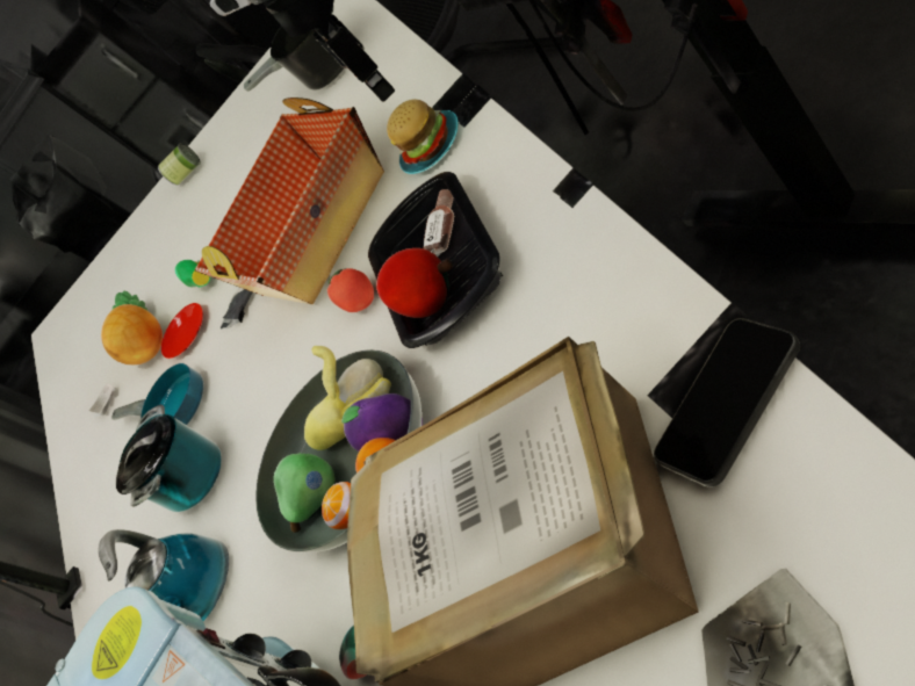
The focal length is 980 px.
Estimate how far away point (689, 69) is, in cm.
227.6
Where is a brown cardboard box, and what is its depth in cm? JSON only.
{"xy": [509, 590], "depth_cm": 76.0}
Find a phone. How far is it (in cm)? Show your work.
Location: (753, 358)
Opposite edges: (682, 475), (770, 326)
Size in pixels = sqrt((770 - 682)^2 + (475 - 326)^2) = 173 px
Actual size: about 15.0 cm
Depth = focal length * actual size / size in pixels = 980 * 15.0 / 173 = 85.0 cm
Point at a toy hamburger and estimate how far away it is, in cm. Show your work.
Location: (404, 130)
Opposite edges: (400, 104), (436, 155)
Size in pixels = sqrt((436 - 400)^2 + (155 - 104)^2) = 62 px
Actual size: about 7.7 cm
Depth = focal length * actual size / size in pixels = 980 * 7.7 / 62 = 121.7 cm
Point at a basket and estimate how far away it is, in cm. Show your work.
Location: (332, 154)
Opposite edges: (250, 291), (348, 108)
Size in pixels = sqrt((348 - 250)^2 + (291 - 108)^2) = 208 px
Actual size: about 27.8 cm
Depth = focal length * actual size / size in pixels = 980 * 27.8 / 208 = 131.0 cm
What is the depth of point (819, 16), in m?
2.092
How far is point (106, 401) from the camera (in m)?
1.566
